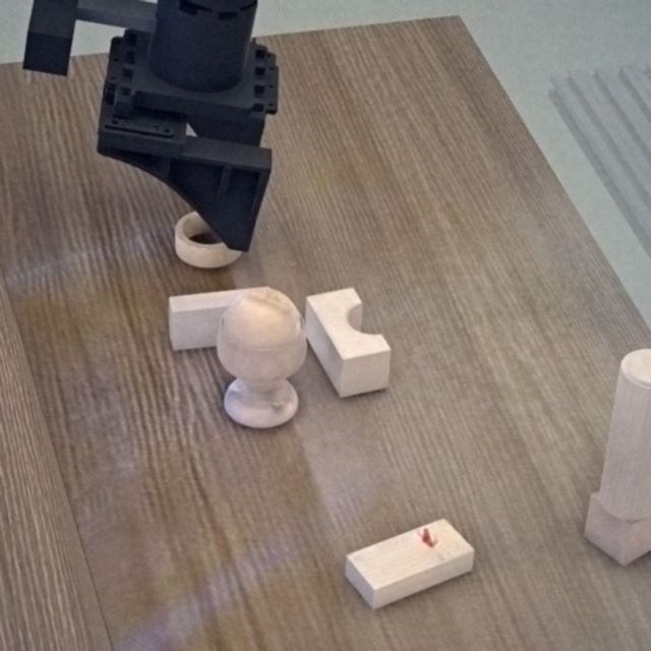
distance camera to the wooden cube at column 625, row 536: 3.7 feet
the wooden rectangular block at column 426, row 556 camera depth: 3.7 feet
closer to camera (the light wooden arch block at column 324, row 314 vs the surface at column 370, row 145): The light wooden arch block at column 324, row 314
the wooden egg cup at column 251, row 388 camera range: 4.0 feet
shallower of the surface at column 471, row 306 and the surface at column 44, row 578: The surface at column 44, row 578
distance camera to the surface at column 314, row 446: 4.0 feet
range to the surface at column 287, row 538: 3.8 feet
